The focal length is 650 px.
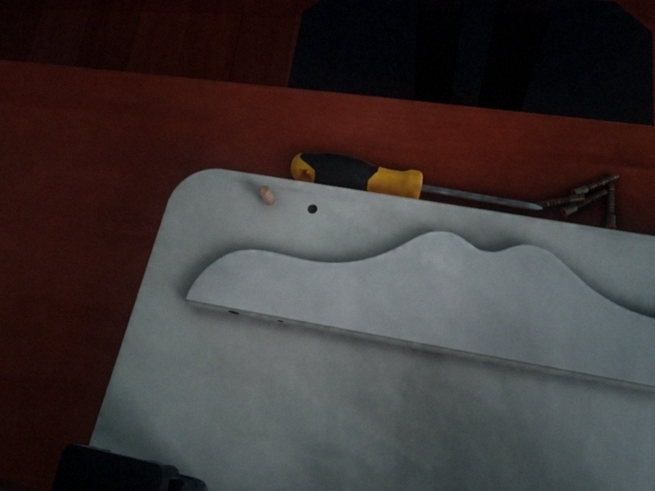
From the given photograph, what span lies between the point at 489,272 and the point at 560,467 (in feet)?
0.425

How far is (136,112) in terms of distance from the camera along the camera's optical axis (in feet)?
2.048

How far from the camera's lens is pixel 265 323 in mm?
459

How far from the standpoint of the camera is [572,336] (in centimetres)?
41.6

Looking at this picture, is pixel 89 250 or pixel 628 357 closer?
pixel 628 357

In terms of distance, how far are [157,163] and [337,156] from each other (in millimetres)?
172

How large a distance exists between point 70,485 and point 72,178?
0.355 meters

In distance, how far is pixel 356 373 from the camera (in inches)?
17.35

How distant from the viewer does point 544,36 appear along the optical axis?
112.3cm

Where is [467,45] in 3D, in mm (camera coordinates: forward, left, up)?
(1133, -242, 347)

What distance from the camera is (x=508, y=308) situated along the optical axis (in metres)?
0.426

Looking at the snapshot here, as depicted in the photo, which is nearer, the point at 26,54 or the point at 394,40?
the point at 394,40

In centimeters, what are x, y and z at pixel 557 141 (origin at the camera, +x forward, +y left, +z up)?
(56.8, -19.9, 9.0)

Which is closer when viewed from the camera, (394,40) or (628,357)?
(628,357)

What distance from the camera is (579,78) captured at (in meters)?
1.086

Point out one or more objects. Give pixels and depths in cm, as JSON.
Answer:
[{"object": "yellow black screwdriver", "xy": [359, 174], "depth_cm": 54.3}, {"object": "screw", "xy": [609, 217], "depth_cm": 53.1}, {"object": "wavy panel", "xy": [530, 295], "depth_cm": 42.8}]

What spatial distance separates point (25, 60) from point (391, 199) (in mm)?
1362

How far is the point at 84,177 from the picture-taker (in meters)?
0.604
